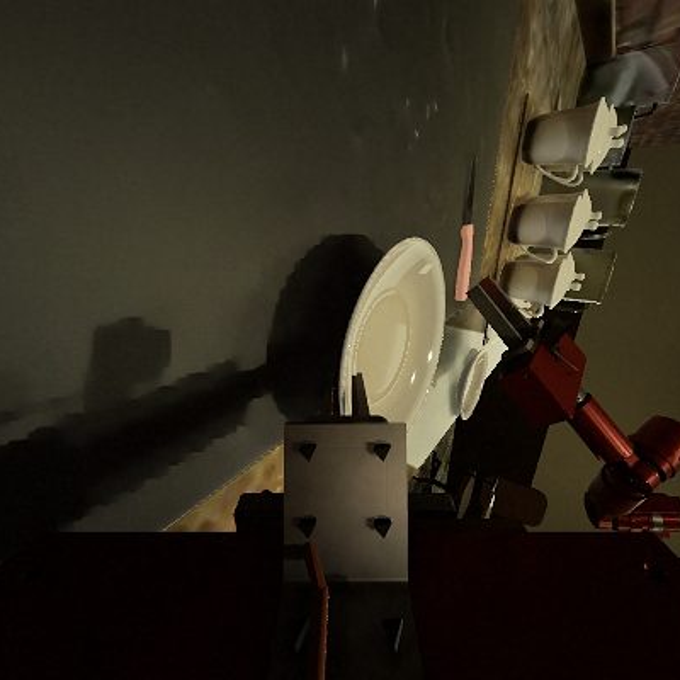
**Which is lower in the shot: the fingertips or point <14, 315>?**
the fingertips

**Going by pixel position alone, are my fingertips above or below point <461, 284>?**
below

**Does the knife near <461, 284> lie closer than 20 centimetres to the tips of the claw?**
no

